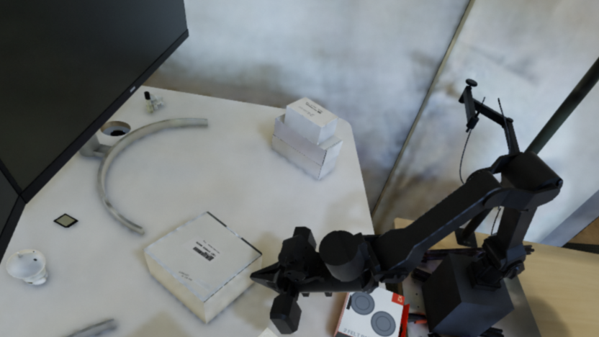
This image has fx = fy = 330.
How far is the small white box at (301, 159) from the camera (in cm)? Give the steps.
Real size ≈ 18.3 cm
Opposite edges: (271, 148), (331, 170)
Size in pixels = √((331 − 271)² + (170 − 148)²) = 64 px
Depth = focal length × real size / size in pixels = 330 × 18.3 / 64 = 94.4 cm
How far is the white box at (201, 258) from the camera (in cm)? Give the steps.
Real size ≈ 16.8 cm
Opposite edges: (171, 231), (240, 294)
Size in pixels = √((240 − 171)² + (294 − 231)²) = 93 px
Depth = focal length × real size / size in pixels = 330 × 16.8 / 93 = 59.6 cm
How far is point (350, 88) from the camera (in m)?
1.281
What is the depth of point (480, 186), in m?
0.474
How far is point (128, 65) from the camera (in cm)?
62.4
